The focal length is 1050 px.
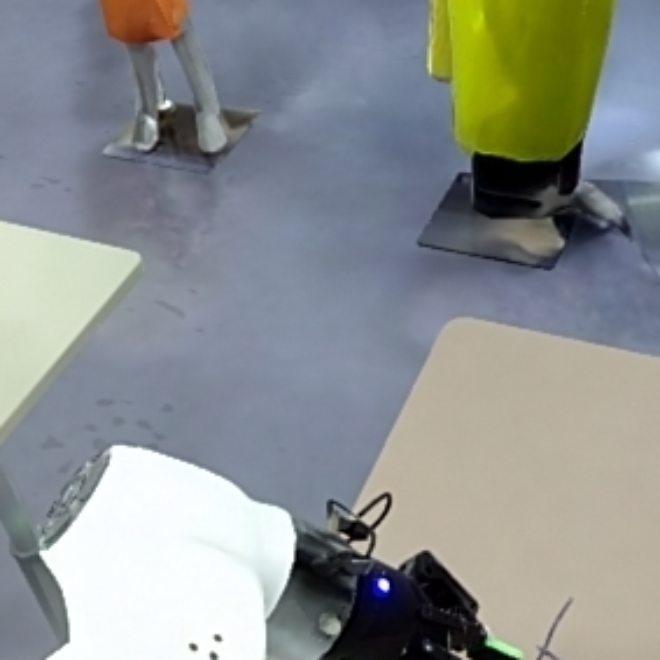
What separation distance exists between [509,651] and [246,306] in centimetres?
190.4

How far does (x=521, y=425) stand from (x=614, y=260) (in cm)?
164.8

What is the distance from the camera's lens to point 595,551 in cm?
93.4

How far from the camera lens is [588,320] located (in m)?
2.446

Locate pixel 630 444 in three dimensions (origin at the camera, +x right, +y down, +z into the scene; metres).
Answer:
(0.293, 0.112, 1.021)

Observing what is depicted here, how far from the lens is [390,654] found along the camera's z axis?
648 mm

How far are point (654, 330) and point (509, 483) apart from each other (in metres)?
1.524

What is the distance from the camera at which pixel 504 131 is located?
2.504 metres

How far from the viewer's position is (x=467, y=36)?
2.374 metres

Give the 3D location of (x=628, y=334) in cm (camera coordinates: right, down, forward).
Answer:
(68.1, 1.2, 240.1)

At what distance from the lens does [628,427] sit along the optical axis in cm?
103.6

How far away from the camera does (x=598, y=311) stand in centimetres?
246.7

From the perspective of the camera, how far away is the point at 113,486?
560 millimetres

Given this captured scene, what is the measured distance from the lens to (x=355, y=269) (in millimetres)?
2659

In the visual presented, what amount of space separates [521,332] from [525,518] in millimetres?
252

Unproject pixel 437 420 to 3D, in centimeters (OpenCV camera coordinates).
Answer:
(10.9, 9.3, 106.5)
